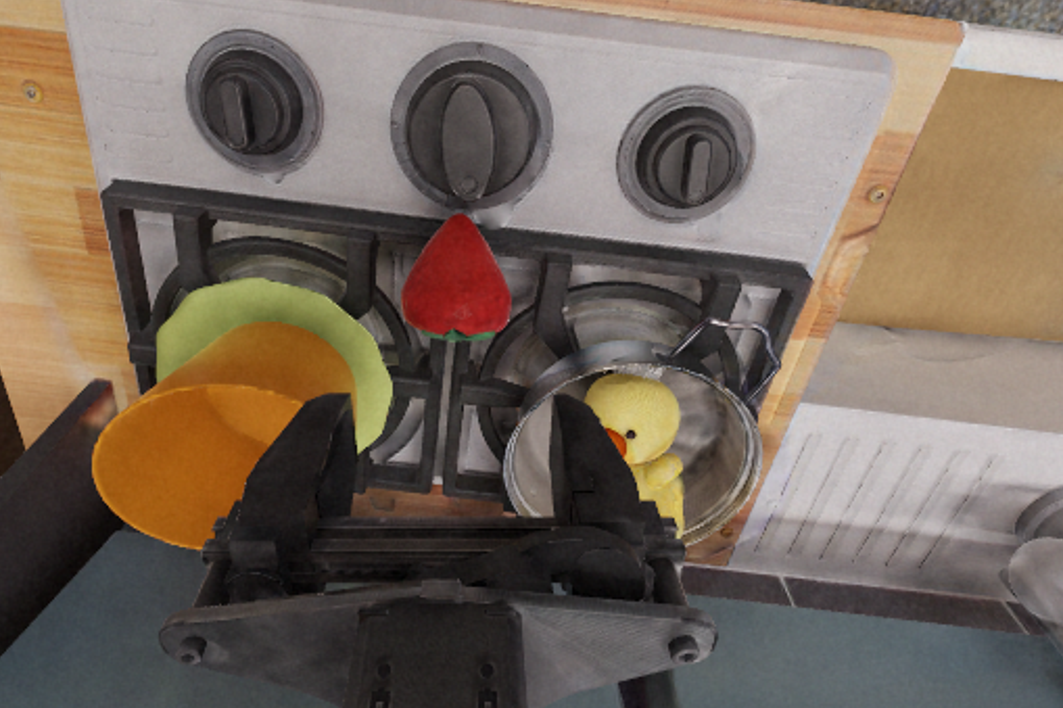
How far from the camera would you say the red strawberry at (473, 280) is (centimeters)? 22.3
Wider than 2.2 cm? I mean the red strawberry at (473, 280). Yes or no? yes
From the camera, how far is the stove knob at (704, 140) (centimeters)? 21.4
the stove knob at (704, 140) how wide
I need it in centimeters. 3.4
